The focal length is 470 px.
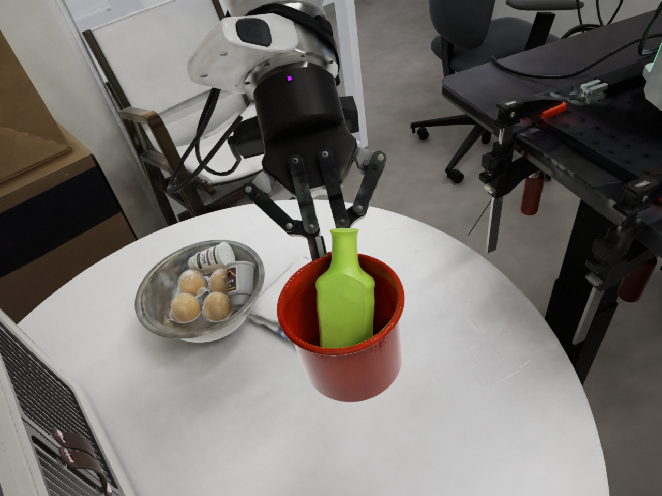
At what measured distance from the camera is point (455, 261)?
2.580ft

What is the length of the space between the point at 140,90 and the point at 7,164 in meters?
0.527

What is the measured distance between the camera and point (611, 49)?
30.63 inches

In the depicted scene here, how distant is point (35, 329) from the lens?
0.806m

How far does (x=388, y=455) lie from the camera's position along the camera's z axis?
0.575 metres

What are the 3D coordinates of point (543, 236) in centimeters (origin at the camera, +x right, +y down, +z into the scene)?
(81.4, -4.5, 181.7)

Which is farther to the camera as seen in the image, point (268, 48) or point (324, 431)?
point (324, 431)

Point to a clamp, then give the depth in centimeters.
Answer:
(609,258), 51.6 centimeters

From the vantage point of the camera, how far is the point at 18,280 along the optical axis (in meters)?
1.228

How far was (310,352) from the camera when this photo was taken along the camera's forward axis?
1.010 ft

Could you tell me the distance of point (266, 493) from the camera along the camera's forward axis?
56.3 centimetres

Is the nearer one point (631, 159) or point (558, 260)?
point (631, 159)

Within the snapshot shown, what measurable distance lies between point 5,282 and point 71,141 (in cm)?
40.1

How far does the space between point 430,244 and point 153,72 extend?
1190mm

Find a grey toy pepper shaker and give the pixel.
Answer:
[236, 288]

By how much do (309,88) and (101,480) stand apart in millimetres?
431

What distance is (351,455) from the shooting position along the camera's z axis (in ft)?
1.905

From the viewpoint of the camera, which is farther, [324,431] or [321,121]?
[324,431]

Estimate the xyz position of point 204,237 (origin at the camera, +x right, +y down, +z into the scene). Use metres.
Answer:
(-0.246, -0.020, 0.920)
